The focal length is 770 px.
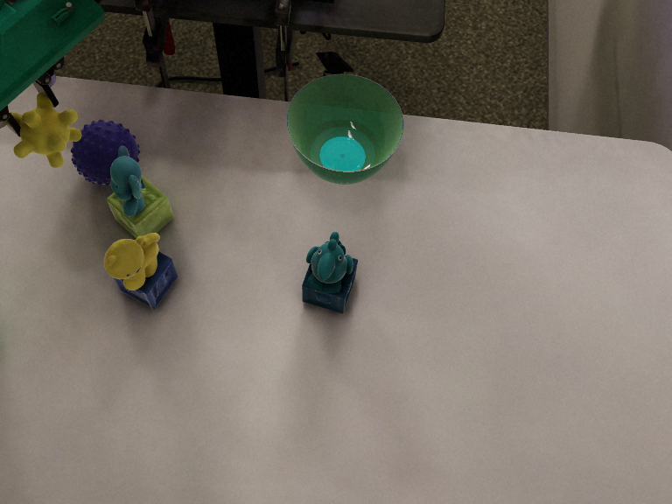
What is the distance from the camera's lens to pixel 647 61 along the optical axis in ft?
4.212

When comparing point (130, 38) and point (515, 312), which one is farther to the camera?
point (130, 38)

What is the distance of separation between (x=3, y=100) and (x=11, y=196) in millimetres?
423

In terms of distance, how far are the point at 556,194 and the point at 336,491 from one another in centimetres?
49.2

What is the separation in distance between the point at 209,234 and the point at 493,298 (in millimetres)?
374

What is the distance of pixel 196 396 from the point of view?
91.3cm

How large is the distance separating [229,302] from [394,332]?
8.19 inches

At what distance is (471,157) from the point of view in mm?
1070

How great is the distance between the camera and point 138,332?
0.944m

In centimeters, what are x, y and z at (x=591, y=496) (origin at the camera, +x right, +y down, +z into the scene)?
(29.1, 27.8, 88.0)

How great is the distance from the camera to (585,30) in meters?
1.684

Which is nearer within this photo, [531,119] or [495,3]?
[531,119]

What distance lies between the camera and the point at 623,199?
1050 millimetres

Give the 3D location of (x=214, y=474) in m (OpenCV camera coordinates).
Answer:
(-0.137, 0.252, 0.875)

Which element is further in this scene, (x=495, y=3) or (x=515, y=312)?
(x=495, y=3)

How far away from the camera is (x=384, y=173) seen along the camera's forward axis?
1054 millimetres

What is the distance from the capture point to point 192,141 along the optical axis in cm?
106.5
